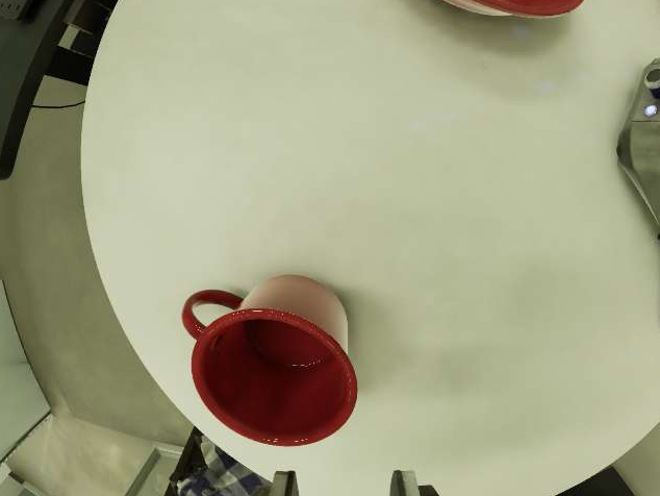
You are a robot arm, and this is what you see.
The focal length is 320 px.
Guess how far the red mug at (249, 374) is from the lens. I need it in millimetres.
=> Close to 206 millimetres.
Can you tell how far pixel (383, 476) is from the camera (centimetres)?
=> It's 26.5 centimetres away.
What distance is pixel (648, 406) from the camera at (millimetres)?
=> The camera is 237 millimetres from pixel (648, 406).
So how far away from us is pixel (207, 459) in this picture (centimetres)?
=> It's roughly 54.4 centimetres from the lens.
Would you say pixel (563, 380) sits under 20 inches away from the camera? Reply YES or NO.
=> YES
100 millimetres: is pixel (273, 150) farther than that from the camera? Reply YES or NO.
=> YES
